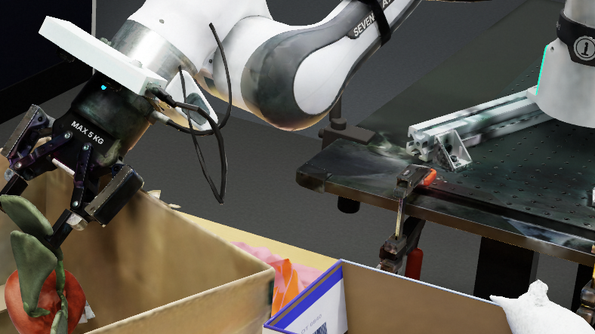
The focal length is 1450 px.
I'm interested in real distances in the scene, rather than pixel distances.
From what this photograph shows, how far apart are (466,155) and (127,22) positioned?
68.7 cm

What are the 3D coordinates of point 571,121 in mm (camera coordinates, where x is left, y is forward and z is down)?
(-380, 2024, -63)

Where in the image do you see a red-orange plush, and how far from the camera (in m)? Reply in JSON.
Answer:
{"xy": [38, 285], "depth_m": 1.393}

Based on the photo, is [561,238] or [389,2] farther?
[561,238]

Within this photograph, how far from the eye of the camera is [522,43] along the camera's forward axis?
2.512 m

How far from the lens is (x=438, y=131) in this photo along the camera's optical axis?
1966mm

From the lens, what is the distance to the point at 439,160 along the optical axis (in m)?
1.962

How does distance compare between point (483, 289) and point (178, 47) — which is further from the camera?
point (483, 289)

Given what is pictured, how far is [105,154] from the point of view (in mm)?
1401

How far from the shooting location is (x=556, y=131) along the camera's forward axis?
211.2 cm

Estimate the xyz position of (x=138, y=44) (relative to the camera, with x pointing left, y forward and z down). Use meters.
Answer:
(0.154, 1.402, -0.118)

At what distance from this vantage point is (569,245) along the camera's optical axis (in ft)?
5.913

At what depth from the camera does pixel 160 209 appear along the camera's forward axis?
4.602 ft

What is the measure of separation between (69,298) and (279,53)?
0.326m

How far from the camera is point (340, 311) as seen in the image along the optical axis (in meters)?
1.413

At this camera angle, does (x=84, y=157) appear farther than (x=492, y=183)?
No

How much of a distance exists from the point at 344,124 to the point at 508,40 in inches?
22.37

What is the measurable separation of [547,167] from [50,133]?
0.798 m
